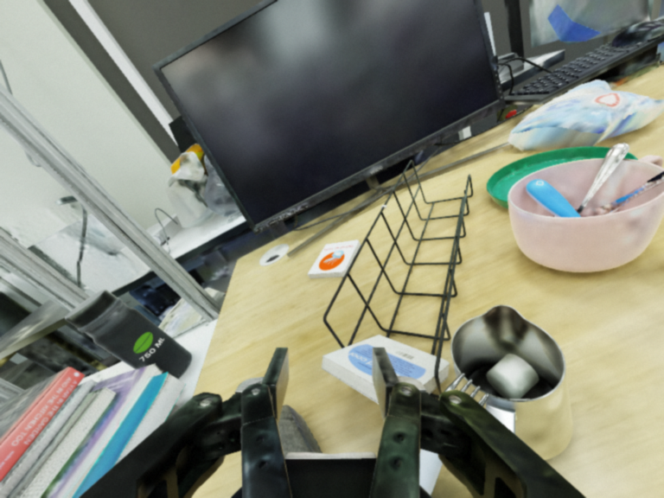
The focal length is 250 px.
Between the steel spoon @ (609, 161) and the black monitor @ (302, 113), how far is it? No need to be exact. Approx. 55 cm
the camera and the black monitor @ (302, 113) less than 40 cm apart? No
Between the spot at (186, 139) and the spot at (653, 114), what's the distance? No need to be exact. Approx. 152 cm
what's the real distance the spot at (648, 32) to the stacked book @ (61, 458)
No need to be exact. Approx. 137 cm
